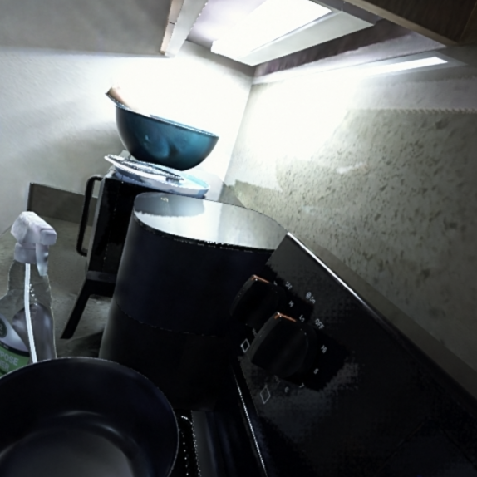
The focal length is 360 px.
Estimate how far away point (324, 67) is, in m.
0.69
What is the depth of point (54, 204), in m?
1.20
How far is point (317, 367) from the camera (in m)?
0.29
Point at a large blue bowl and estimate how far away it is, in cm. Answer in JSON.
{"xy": [147, 136], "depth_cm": 88.8}
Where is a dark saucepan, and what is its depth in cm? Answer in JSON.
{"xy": [96, 444], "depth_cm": 41.6}
